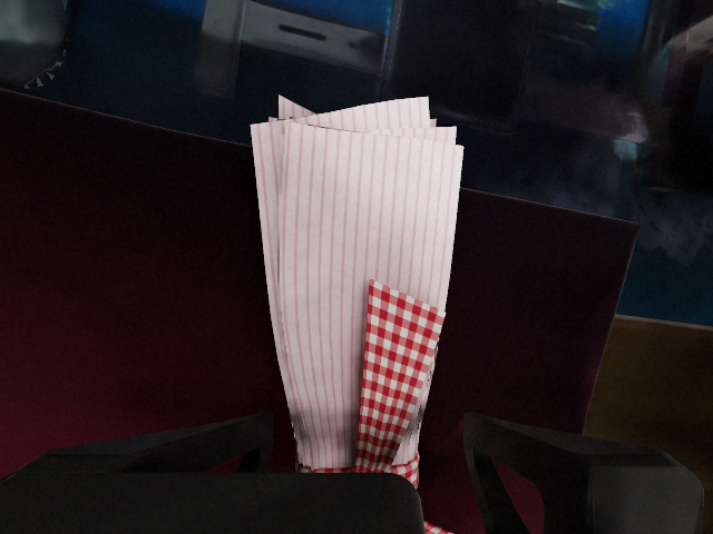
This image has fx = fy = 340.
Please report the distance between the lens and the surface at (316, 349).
4.7 inches
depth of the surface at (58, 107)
5.4 inches
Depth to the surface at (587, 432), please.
7.3 inches
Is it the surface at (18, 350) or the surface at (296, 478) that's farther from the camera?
The surface at (18, 350)
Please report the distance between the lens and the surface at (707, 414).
7.5 inches
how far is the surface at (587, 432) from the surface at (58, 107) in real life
11.4 inches
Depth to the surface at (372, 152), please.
4.5 inches
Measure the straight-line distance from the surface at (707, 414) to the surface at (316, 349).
9.6 inches
